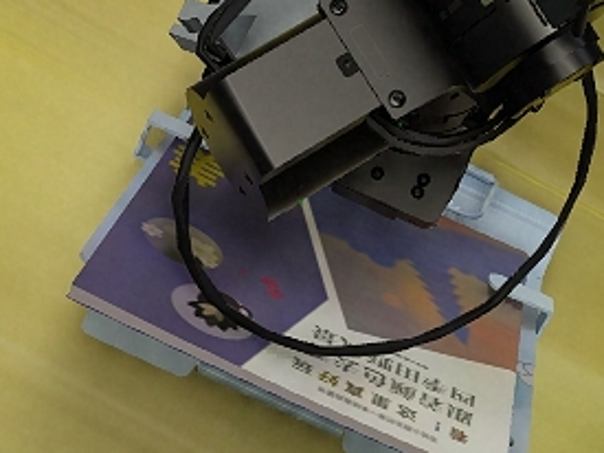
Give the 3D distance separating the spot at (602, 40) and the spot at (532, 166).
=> Around 8.0 cm.
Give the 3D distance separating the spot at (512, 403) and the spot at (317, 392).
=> Around 10.3 cm.
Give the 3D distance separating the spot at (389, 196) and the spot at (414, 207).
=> Around 1.1 cm.
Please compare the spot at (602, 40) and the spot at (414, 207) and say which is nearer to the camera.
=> The spot at (414, 207).
